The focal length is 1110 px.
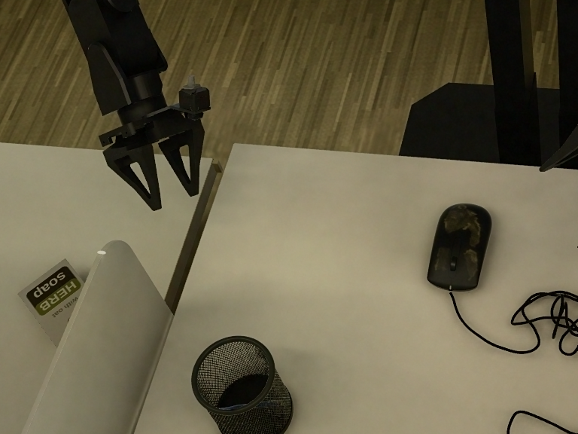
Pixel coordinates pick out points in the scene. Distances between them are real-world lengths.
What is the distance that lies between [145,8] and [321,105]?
0.607m

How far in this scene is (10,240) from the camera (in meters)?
1.470

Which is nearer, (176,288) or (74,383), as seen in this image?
(74,383)

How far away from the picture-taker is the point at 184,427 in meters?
1.217

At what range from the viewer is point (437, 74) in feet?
8.217

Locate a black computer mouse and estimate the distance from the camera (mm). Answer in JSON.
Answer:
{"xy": [462, 224], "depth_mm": 1243}

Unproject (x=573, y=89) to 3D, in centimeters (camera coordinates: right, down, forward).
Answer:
(40.4, -18.1, 157.8)

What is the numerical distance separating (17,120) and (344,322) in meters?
1.680

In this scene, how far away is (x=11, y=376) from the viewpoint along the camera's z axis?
1350mm

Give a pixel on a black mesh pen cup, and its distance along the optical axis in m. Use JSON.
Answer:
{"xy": [257, 424], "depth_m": 1.141}

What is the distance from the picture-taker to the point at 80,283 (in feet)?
4.436

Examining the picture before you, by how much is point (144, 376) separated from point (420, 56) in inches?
58.04

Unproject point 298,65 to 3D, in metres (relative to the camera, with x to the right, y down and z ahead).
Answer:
(0.022, -0.357, 2.615)

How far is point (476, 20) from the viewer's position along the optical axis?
2568 millimetres

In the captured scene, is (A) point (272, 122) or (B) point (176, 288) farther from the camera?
(A) point (272, 122)

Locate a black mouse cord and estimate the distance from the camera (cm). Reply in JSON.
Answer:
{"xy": [562, 307], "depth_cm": 116.1}

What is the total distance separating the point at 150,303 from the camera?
125.3 centimetres

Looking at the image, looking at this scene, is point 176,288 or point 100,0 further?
point 176,288

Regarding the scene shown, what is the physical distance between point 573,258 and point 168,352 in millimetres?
469

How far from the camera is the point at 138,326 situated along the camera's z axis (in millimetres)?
1231
